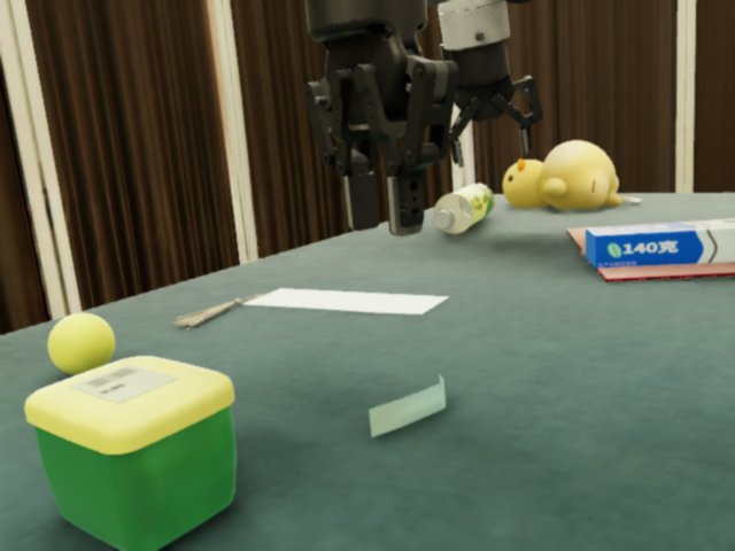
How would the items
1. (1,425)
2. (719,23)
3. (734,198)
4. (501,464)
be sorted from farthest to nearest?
(719,23) > (734,198) > (1,425) > (501,464)

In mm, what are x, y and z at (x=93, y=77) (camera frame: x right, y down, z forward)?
(-493, -356, 1243)

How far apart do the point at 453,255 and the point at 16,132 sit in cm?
72.6

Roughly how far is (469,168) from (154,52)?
0.820 meters

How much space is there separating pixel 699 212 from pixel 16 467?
3.197 ft

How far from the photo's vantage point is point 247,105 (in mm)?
1658

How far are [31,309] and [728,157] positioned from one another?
169.1 centimetres

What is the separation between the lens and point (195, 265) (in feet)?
5.037

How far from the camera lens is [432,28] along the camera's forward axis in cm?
171.7

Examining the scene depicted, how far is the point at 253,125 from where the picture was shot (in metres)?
1.670

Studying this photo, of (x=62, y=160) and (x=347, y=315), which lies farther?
(x=62, y=160)

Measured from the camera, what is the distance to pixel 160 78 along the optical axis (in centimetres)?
141.5

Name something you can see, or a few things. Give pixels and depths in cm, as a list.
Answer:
- yellow plush toy [530, 186]: 121.5 cm
- green box [136, 470]: 29.6 cm
- white bookmark [301, 301]: 73.0 cm
- pale strip [405, 416]: 41.8 cm
- bottle [477, 196]: 107.7 cm
- red certificate [729, 268]: 69.6 cm

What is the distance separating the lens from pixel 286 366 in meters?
0.541

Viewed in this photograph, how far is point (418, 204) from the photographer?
0.432m

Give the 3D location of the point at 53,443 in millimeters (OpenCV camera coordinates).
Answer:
(-147, 79, 324)

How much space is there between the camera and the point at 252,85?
1.651m

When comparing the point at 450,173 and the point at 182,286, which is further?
the point at 450,173
